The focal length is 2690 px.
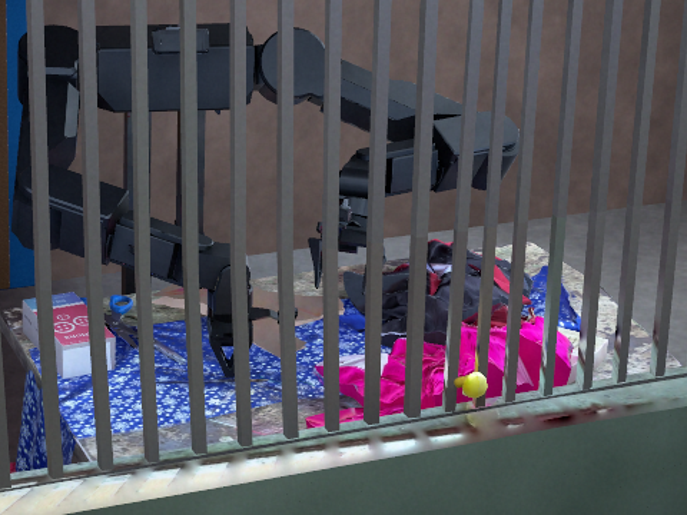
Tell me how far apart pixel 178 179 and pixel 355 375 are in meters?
0.684

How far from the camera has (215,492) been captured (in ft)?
12.656

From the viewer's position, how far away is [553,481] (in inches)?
161.48

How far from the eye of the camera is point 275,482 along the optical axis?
3.893 meters

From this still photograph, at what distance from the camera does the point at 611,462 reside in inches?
162.75

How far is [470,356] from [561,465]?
220mm

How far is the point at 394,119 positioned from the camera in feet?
14.855

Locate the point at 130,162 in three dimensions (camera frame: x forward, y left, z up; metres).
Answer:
(4.656, 0.368, 0.165)

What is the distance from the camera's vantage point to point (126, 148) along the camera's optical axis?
15.302 ft

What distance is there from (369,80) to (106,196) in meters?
0.603

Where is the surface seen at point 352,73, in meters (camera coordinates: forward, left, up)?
(4.535, -0.016, 0.310)

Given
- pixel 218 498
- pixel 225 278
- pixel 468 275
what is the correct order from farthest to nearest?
1. pixel 468 275
2. pixel 225 278
3. pixel 218 498

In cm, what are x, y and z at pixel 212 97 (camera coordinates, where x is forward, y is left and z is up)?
(449.4, 21.9, 26.7)

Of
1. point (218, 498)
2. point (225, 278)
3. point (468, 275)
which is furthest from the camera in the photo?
point (468, 275)

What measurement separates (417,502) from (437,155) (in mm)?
718

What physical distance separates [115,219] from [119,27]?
0.499 m

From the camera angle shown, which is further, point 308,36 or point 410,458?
point 308,36

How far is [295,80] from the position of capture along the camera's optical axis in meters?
4.491

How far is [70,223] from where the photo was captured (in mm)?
4140

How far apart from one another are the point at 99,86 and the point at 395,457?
89.6cm

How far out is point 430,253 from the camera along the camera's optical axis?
4.619 metres

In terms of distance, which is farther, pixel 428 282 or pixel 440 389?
pixel 428 282
